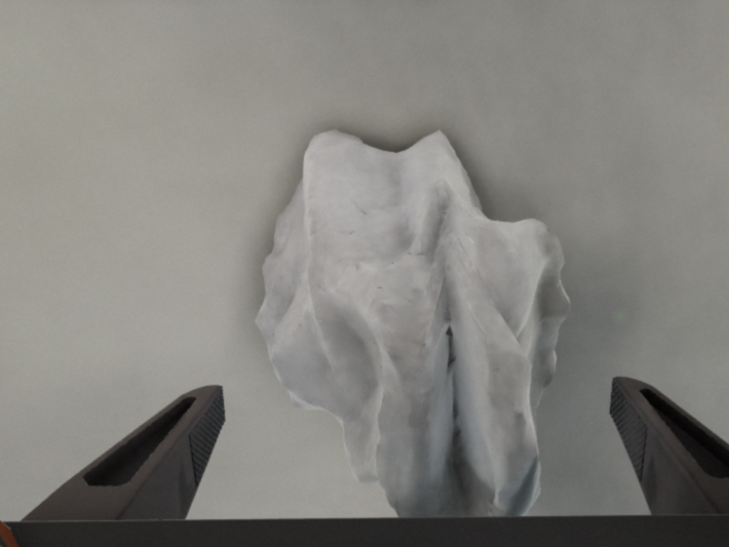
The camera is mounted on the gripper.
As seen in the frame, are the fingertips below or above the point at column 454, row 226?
The fingertips appear below the point at column 454, row 226 in the frame.
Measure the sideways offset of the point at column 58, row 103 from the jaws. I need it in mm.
105 millimeters left or so.
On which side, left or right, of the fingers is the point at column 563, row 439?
The answer is right.
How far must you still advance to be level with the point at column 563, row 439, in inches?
4.0 inches or so.
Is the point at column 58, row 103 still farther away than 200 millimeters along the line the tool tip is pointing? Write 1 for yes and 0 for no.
0
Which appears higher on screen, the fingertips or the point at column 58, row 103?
In the image, the point at column 58, row 103 appears higher than the fingertips.
